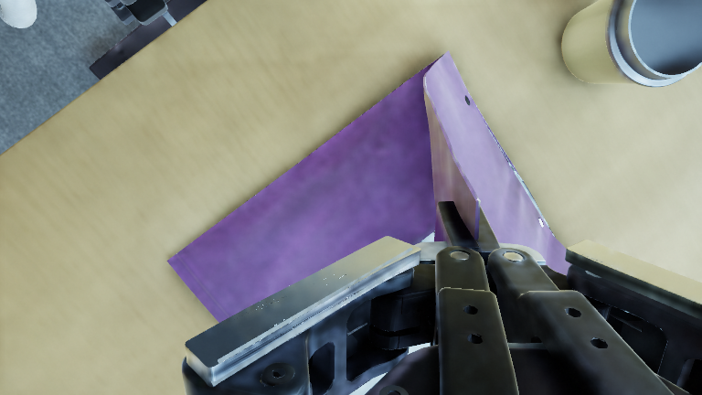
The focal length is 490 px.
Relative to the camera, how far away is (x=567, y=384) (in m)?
0.085

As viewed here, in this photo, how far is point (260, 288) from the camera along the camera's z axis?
13.29 inches

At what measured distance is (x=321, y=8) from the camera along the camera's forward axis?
0.326m

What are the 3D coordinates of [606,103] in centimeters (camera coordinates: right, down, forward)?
(19.6, -7.2, 37.8)

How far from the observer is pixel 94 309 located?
0.326m

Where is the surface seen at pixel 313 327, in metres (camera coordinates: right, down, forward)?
(-0.007, 0.026, 0.098)

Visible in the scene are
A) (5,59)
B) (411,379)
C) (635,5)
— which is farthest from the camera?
(5,59)

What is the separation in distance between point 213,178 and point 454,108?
6.50 inches

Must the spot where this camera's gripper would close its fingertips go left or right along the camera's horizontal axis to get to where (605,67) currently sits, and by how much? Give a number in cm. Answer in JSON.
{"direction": "right", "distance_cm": 13.1}

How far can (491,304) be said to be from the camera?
3.81 inches

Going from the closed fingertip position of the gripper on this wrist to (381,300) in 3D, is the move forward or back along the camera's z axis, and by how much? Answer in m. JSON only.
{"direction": "back", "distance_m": 0.052}

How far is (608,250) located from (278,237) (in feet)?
0.802

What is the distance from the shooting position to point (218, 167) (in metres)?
0.328

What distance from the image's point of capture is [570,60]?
13.94 inches

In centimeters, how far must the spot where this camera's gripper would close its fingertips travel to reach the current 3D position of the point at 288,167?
18.8

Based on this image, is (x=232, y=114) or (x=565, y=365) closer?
(x=565, y=365)

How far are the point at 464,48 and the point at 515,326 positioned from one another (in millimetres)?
280

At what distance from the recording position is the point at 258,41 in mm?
322

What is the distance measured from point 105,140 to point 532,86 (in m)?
0.299

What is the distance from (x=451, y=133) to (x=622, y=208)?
0.198 m

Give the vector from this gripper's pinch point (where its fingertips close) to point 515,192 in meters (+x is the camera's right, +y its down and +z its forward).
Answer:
(0.081, -0.014, 0.178)

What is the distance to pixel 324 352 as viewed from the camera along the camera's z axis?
0.354 feet

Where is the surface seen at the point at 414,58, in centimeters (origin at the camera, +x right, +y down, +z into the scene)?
(4.4, -9.7, 34.3)

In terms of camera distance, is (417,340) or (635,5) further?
(635,5)

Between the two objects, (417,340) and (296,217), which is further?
(296,217)

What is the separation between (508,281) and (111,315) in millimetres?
298

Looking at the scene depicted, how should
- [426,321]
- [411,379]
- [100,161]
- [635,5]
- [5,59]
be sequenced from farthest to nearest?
[5,59] > [635,5] > [100,161] > [426,321] > [411,379]
